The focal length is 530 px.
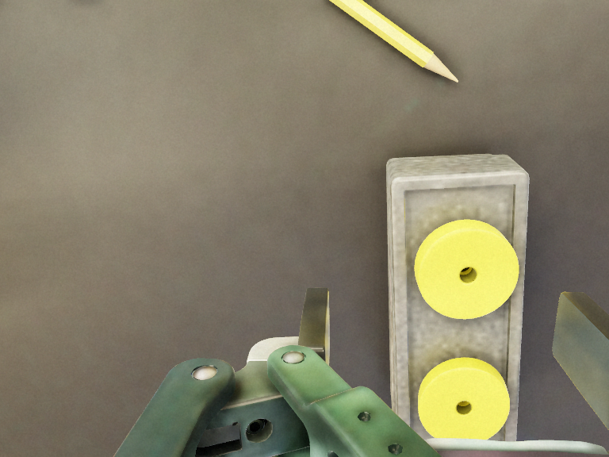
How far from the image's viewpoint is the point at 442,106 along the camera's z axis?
0.774ft

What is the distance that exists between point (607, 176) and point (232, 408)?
0.687 ft

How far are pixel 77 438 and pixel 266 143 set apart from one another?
202mm

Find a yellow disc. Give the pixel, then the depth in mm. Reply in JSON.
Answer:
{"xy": [485, 389], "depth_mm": 203}

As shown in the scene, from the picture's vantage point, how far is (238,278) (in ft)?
0.884

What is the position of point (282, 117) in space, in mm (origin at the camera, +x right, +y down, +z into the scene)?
(-10, -50, 243)

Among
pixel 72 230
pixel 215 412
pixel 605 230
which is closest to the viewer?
pixel 215 412

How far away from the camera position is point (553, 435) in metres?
0.284

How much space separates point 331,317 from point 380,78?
0.119m

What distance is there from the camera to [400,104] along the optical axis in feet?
0.778

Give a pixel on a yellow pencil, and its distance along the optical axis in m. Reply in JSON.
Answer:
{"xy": [427, 62], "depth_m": 0.224}

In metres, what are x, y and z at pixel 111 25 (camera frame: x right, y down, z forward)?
(-0.084, -0.088, 0.237)

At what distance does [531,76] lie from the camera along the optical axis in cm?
22.9

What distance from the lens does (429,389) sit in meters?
0.206

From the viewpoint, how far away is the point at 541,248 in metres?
0.252

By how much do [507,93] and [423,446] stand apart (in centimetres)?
19.0

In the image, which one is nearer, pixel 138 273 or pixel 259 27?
pixel 259 27

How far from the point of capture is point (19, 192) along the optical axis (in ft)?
0.867

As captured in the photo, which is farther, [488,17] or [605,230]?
[605,230]
